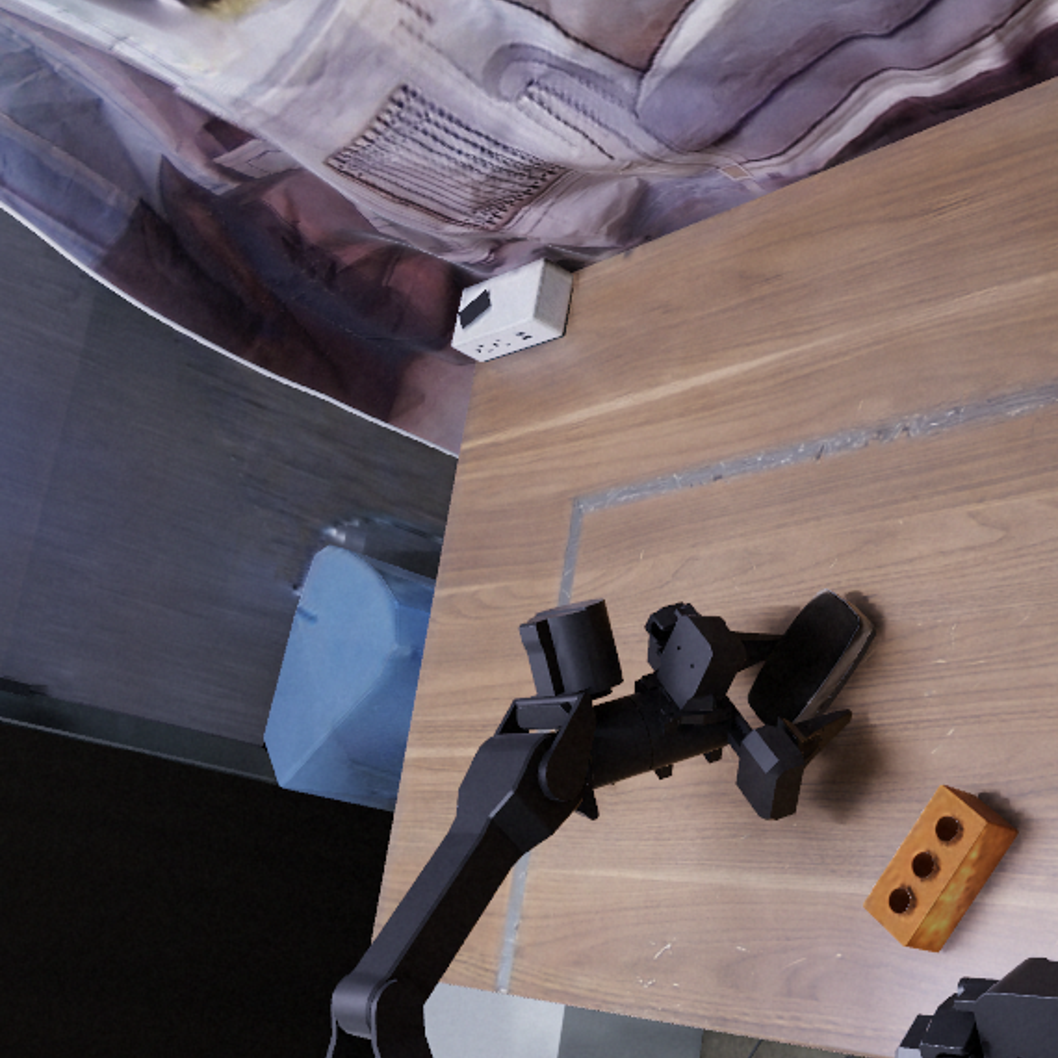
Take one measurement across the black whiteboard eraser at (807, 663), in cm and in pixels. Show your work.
Real span ≈ 6.2 cm
Edge pixels: (777, 643), (842, 686)
Span in pixels = √((842 - 777)² + (686 - 643)²) = 78 px
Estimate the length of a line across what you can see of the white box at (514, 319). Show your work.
Real span ≈ 8.4 cm
Edge pixels: (500, 274), (524, 348)
Span in pixels = √((524 - 500)² + (348 - 274)²) = 78 px
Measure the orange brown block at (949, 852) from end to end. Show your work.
Real span ≈ 10.7 cm
Edge pixels: (893, 937), (983, 802)
Span in pixels = √((983 - 893)² + (937 - 802)²) = 162 px
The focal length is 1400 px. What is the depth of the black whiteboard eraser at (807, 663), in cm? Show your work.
Distance from the camera = focal length × real span / span in pixels = 1400 × 6.2 / 78 = 111.3 cm
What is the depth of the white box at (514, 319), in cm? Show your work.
Distance from the camera = focal length × real span / span in pixels = 1400 × 8.4 / 78 = 150.8 cm
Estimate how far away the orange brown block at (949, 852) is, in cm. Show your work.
Distance from the camera = focal length × real span / span in pixels = 1400 × 10.7 / 162 = 92.5 cm
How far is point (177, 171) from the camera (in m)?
1.436
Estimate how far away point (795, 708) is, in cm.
105.6
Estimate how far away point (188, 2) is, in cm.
116.2
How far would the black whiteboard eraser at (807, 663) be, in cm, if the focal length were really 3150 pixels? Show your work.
Distance from the camera = focal length × real span / span in pixels = 3150 × 6.2 / 78 = 250.4 cm
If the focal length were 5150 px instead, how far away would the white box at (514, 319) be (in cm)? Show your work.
Distance from the camera = focal length × real span / span in pixels = 5150 × 8.4 / 78 = 554.6 cm
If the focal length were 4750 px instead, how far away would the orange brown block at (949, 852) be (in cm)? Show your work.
Distance from the camera = focal length × real span / span in pixels = 4750 × 10.7 / 162 = 313.7 cm
